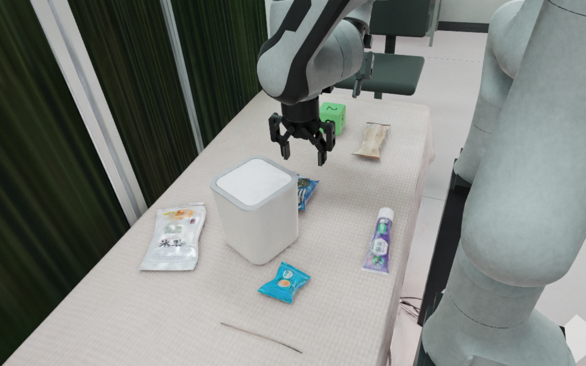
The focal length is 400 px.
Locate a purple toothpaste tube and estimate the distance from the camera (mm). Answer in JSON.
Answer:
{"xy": [380, 253], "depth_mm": 819}

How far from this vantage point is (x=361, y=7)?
88.0 cm

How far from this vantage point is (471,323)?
53.7 centimetres

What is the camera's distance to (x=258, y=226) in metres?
0.753

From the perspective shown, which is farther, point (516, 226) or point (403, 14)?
point (403, 14)

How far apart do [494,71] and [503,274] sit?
630 millimetres

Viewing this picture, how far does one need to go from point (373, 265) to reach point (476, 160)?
1.197ft

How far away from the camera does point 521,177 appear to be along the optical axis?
0.357 m

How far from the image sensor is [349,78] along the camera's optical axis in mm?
2126

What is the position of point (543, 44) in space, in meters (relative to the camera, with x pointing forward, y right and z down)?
(0.332, 0.209, -0.116)

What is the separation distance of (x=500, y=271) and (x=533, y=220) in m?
0.058

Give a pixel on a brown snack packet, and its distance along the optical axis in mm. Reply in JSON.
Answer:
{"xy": [374, 137], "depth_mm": 1136}

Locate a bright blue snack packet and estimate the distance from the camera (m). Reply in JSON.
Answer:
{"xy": [288, 281], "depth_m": 0.761}

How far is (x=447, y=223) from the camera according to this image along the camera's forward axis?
3.472 feet

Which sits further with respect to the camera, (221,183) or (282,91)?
(221,183)

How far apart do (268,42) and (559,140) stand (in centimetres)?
39.0

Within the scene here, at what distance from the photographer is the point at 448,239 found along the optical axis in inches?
42.88

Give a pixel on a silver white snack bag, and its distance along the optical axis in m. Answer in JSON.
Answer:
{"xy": [177, 221], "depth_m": 0.914}

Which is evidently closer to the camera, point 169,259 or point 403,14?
point 169,259

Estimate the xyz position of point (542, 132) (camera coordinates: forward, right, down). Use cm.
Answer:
(34.6, 21.7, -4.4)

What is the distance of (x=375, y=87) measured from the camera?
6.824 feet

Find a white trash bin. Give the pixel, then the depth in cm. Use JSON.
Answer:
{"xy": [242, 191], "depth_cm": 76.5}
